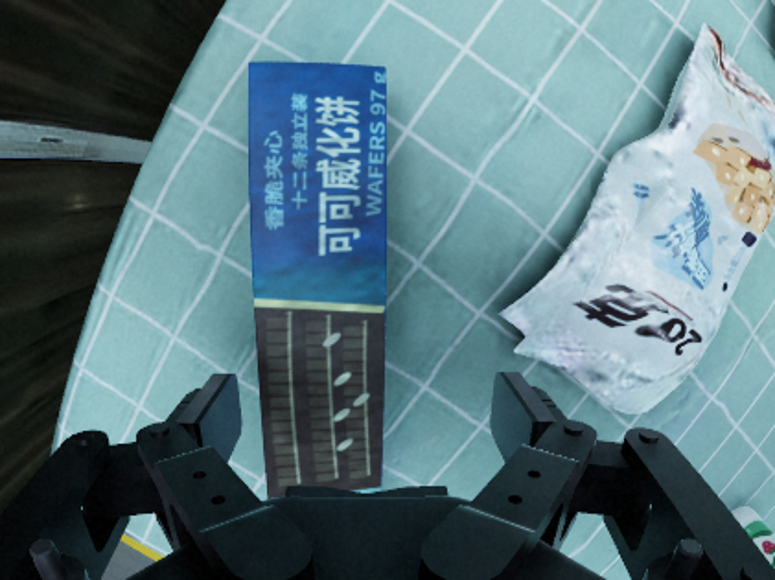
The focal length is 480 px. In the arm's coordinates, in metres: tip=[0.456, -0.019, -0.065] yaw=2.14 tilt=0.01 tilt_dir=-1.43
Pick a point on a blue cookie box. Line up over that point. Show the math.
Blue cookie box: pixel (328, 238)
Where the gripper would land: (366, 365)
Gap right in the picture ≈ -0.013 m
Gap up in the picture ≈ 0.047 m
Picture right, in the arm's axes = (cos(yaw), sin(yaw)) = (cos(2.14), sin(2.14)) = (-0.539, 0.842)
Picture up, in the arm's axes = (-sin(yaw), cos(yaw)) = (-0.842, -0.539)
Move = gap right × picture right + gap up × picture up = -0.013 × (-0.539, 0.842) + 0.047 × (-0.842, -0.539) = (-0.033, -0.036) m
New position = tip + move = (0.456, -0.019) + (-0.033, -0.036) = (0.423, -0.055) m
Distance to move = √((-0.033)² + (-0.036)²) = 0.049 m
Lined up before moving (within 0.02 m)? 0.049 ≥ 0.02, so no
